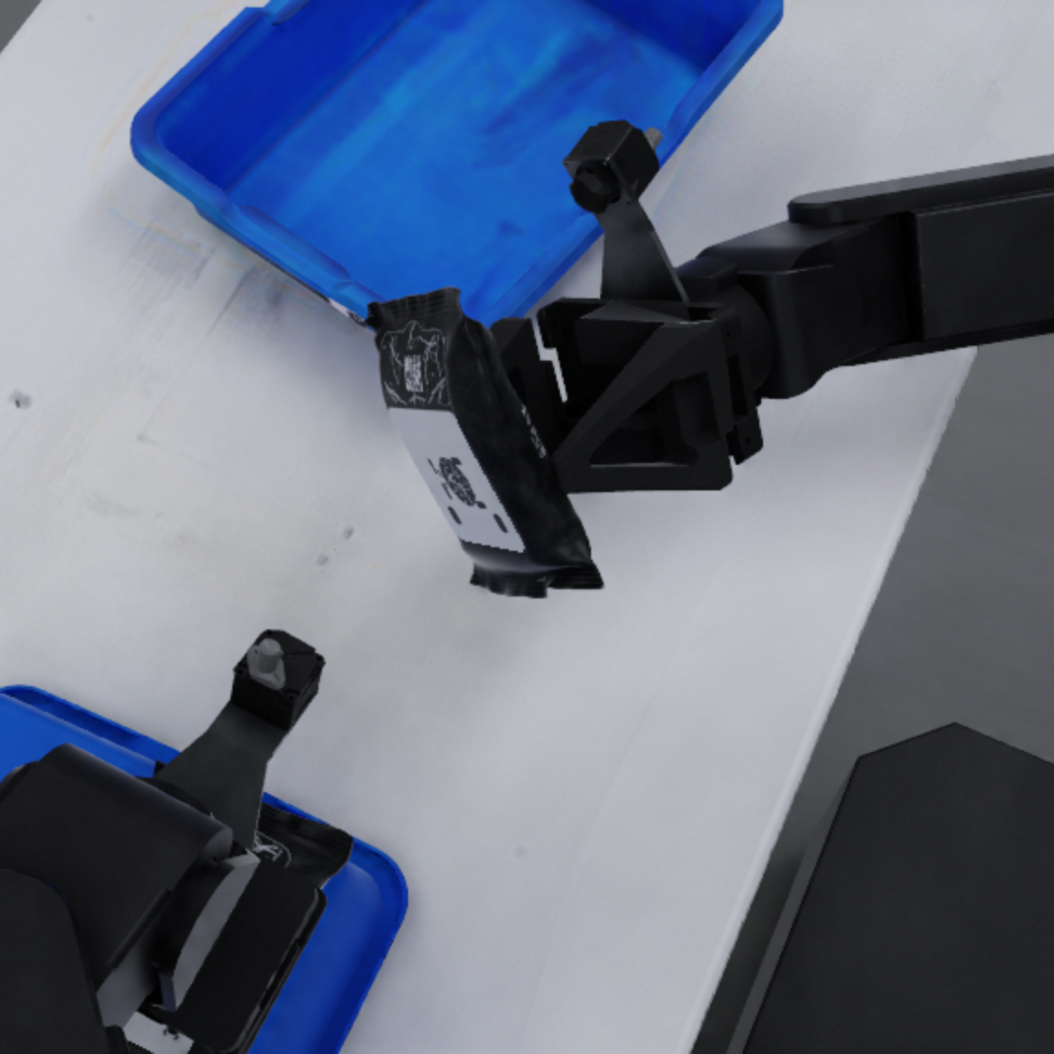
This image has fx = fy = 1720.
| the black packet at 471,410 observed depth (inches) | 24.5 |
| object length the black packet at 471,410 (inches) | 5.1 |
